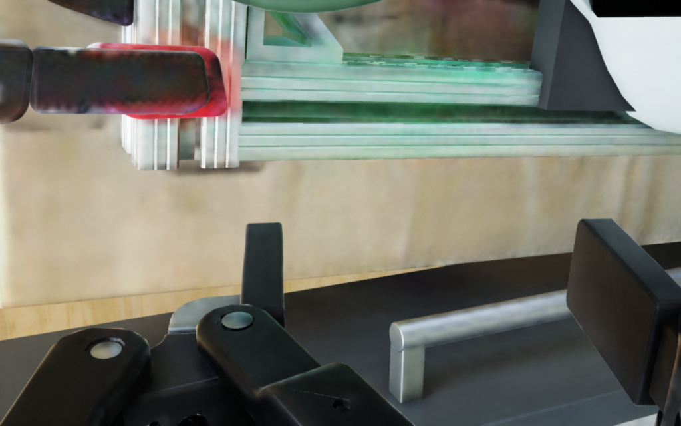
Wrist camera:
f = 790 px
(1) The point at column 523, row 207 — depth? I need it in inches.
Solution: 15.8
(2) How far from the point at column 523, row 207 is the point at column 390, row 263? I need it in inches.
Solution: 3.0
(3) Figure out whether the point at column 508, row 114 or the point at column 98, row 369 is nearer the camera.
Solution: point at column 98, row 369
